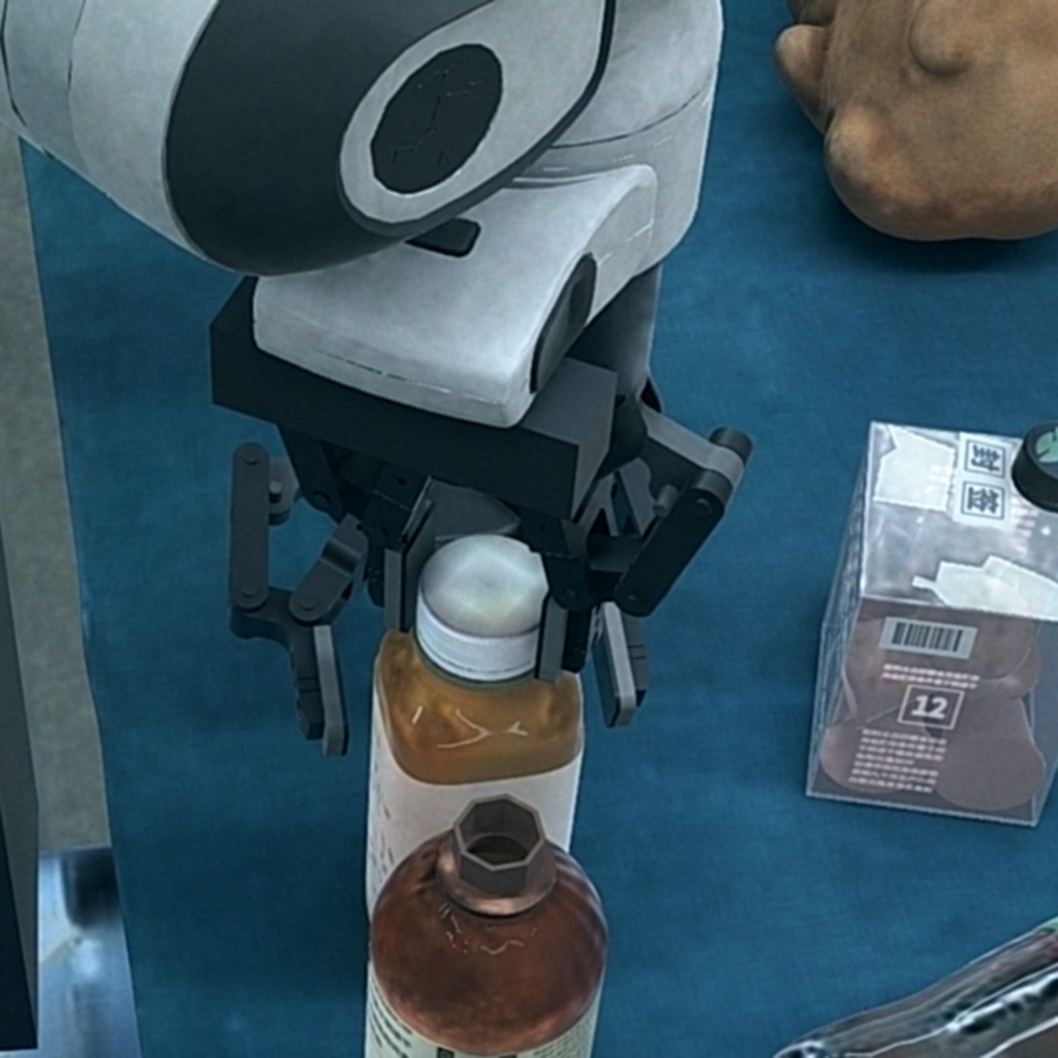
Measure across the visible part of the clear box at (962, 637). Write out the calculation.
Physical size ≈ 13.7 cm
Endpoints: (939, 812), (990, 435)
Size in the image = √((990 - 939)² + (812 - 435)²) = 380 px
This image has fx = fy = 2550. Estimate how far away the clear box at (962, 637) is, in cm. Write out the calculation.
Depth = focal length · physical size / size in the image = 2550 · 13.7 / 380 = 91.9 cm
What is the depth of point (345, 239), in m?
0.483
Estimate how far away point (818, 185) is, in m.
1.136
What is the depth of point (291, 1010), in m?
0.844
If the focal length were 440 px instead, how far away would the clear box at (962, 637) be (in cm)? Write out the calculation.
Depth = focal length · physical size / size in the image = 440 · 13.7 / 380 = 15.9 cm
